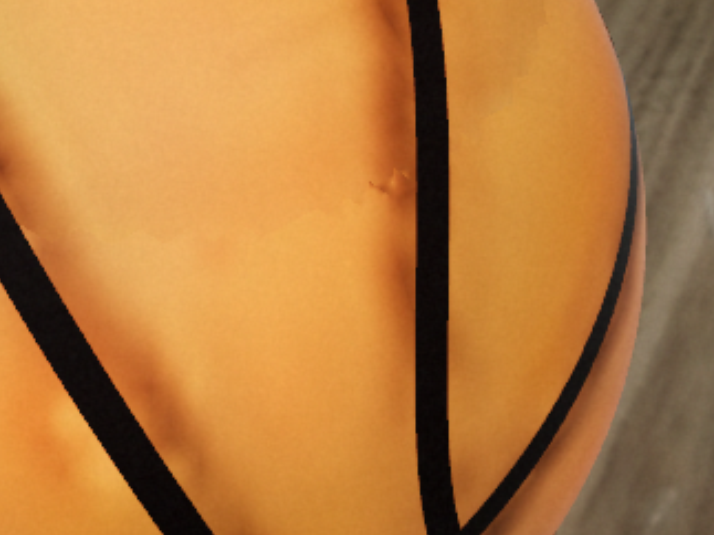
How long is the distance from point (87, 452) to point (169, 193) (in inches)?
0.78

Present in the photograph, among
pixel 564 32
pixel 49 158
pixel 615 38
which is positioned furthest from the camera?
pixel 615 38

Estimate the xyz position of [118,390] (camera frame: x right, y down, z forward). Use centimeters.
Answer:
(-1.7, 0.9, 8.4)

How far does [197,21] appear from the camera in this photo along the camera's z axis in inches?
3.36

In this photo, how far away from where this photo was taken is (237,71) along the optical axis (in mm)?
86

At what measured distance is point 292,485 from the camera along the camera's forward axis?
9.0cm

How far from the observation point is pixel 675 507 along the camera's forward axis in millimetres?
202

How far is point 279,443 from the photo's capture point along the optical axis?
0.291 ft

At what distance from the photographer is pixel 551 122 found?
10.3 centimetres

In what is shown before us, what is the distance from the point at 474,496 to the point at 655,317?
0.132 meters

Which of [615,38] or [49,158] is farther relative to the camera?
[615,38]

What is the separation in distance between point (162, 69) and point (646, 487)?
0.466 ft

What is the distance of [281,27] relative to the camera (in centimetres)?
8.8

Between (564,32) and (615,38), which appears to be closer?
(564,32)

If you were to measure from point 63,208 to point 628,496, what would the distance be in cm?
14.1

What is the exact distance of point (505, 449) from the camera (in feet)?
0.336

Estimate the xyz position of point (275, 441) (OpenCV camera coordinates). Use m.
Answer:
(-0.006, 0.013, 0.089)

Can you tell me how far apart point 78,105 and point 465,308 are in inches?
1.34

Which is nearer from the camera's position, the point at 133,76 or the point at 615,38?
the point at 133,76

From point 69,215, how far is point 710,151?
0.653 feet

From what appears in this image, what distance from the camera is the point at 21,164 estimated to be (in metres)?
0.081

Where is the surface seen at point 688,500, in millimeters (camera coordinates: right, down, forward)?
(52, 37, 203)

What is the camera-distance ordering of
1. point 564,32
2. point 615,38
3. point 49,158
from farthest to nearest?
1. point 615,38
2. point 564,32
3. point 49,158
